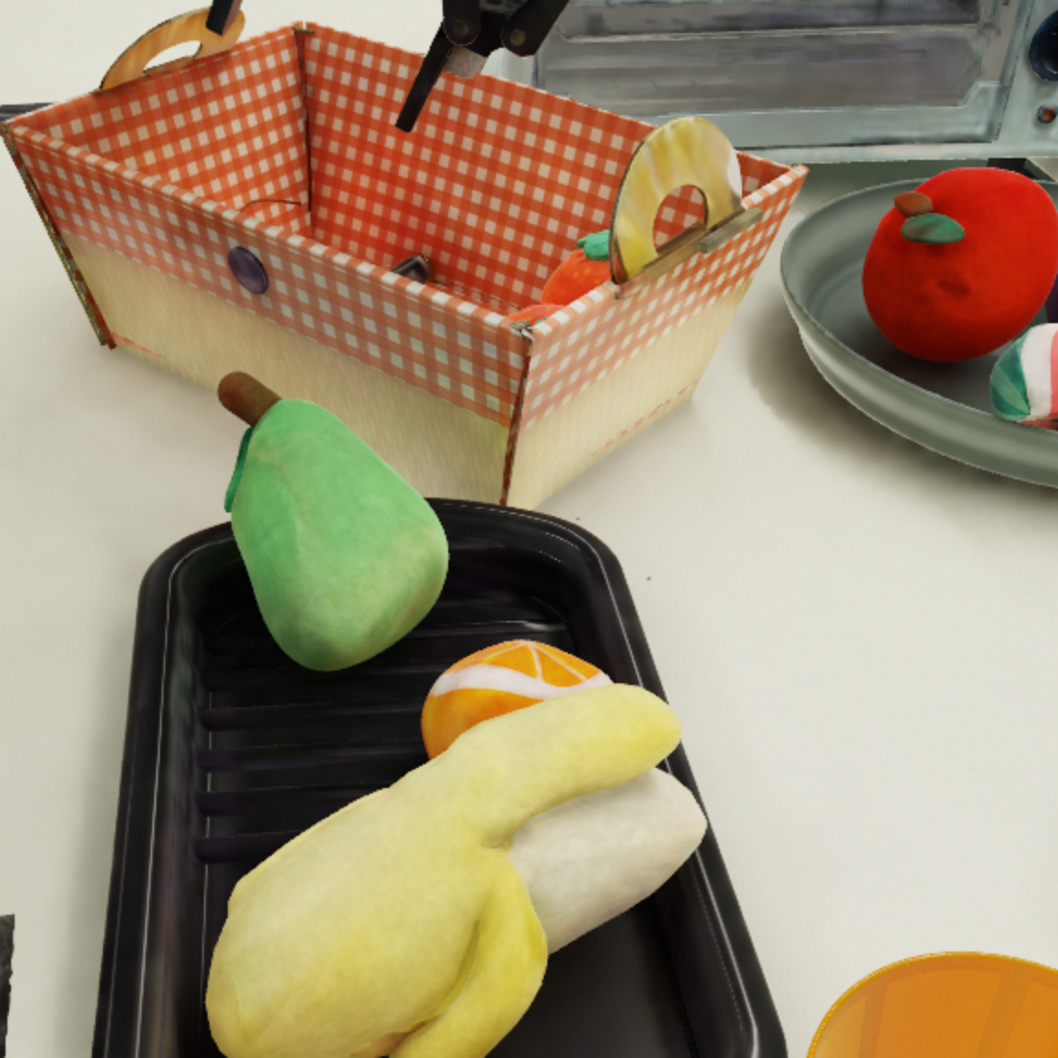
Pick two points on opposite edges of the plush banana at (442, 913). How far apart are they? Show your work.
Actual span ≈ 12.3 cm
Opposite edges: (220, 1051), (668, 774)
Span in the image = √((668 - 220)² + (1051 - 774)²) = 527 px
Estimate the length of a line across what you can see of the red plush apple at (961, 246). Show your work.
Actual span ≈ 7.9 cm
Opposite edges: (961, 167), (961, 359)
Span in the image = 359 - 167 = 192 px
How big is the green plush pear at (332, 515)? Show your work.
Actual span ≈ 8.2 cm
Opposite edges: (291, 398), (380, 651)
Span in the image = √((380 - 291)² + (651 - 398)²) = 268 px
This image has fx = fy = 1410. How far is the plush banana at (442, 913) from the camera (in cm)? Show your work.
Depth = focal length · actual span / span in the image = 1410 · 12.3 / 527 = 32.9 cm
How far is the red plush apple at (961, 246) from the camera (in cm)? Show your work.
Depth = focal length · actual span / span in the image = 1410 · 7.9 / 192 = 58.0 cm
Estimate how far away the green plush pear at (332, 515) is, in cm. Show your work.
Depth = focal length · actual span / span in the image = 1410 · 8.2 / 268 = 43.1 cm
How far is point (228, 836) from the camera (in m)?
0.391
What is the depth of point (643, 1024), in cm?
35.0
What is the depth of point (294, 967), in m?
0.311
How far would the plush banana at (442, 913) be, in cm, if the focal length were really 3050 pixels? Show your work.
Depth = focal length · actual span / span in the image = 3050 · 12.3 / 527 = 71.2 cm
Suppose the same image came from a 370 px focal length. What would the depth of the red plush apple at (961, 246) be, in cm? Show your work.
Depth = focal length · actual span / span in the image = 370 · 7.9 / 192 = 15.2 cm
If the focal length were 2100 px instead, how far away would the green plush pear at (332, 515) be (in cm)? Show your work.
Depth = focal length · actual span / span in the image = 2100 · 8.2 / 268 = 64.3 cm
